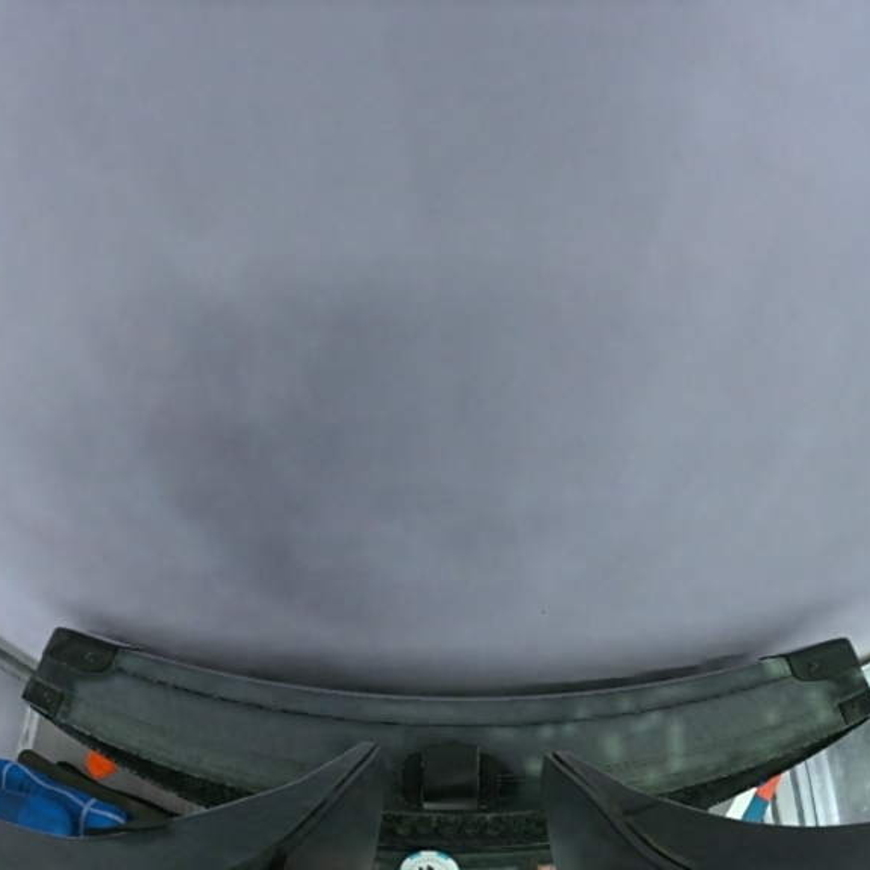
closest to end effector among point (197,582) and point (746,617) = point (197,582)
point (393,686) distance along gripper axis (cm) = 5.3
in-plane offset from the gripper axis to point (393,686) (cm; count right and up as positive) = (-2.8, -3.9)
